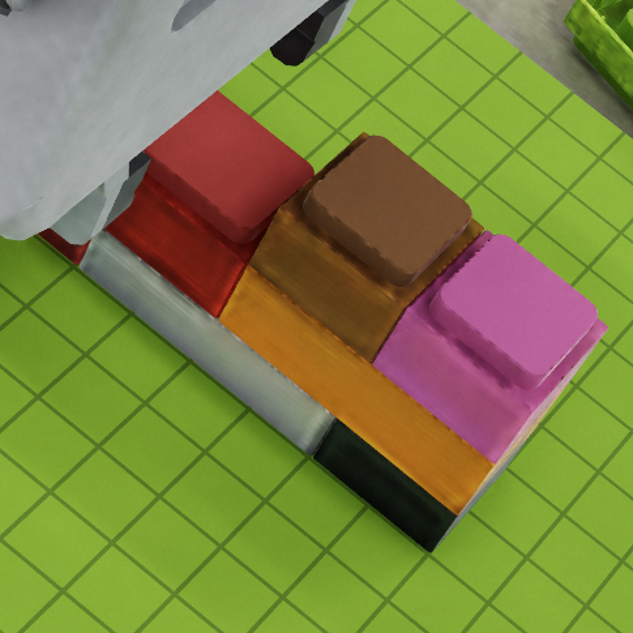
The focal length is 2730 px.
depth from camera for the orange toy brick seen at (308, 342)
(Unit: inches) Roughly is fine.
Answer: 22
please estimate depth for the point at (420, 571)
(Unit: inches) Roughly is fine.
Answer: 22
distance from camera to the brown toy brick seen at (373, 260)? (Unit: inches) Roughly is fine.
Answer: 21
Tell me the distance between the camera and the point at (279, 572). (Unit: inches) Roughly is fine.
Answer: 21
